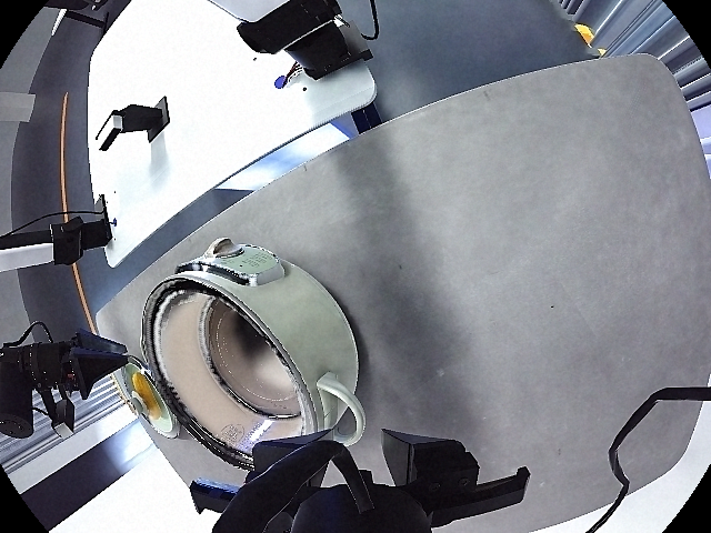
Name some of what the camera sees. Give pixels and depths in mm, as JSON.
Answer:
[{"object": "green steamer", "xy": [260, 327], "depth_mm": 194}]

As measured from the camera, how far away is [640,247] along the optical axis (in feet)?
0.672

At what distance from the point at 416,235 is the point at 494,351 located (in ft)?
0.522

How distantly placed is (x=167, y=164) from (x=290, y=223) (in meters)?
0.260

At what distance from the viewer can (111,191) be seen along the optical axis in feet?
1.404

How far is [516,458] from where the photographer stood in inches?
11.44

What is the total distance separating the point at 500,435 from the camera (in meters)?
0.293

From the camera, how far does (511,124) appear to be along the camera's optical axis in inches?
9.19

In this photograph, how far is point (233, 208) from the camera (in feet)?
1.129

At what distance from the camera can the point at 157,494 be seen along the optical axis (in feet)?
2.328

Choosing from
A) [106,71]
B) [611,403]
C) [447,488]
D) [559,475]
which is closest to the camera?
[447,488]

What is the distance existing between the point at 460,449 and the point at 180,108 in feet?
1.728

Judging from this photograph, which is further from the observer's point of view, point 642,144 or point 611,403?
point 611,403

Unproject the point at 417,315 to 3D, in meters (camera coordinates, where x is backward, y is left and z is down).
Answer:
(-0.299, -0.068, 0.054)

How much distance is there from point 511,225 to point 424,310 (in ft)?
0.424

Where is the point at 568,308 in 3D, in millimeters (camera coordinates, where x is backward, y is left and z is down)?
(-247, -236, 46)

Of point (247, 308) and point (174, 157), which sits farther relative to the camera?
point (174, 157)

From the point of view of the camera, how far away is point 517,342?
270mm
